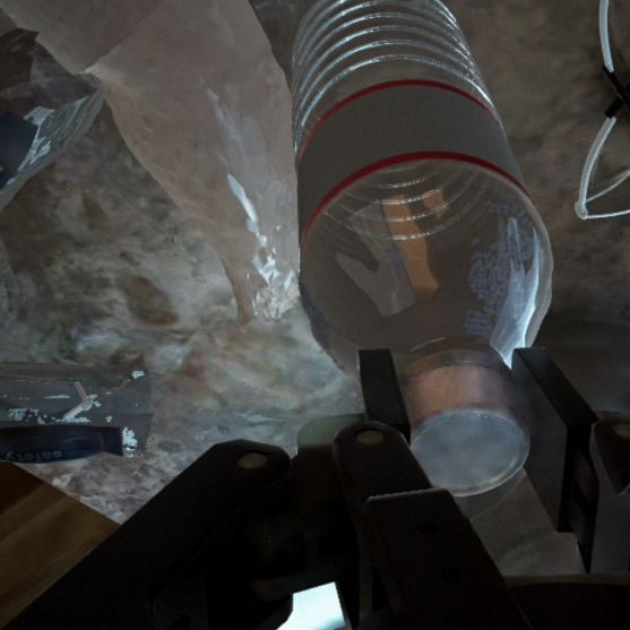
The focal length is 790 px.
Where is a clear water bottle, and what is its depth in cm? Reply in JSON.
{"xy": [372, 192], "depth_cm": 17.7}
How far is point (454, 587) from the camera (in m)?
0.085
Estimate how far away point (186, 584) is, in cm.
9.7
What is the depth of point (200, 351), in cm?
51.5
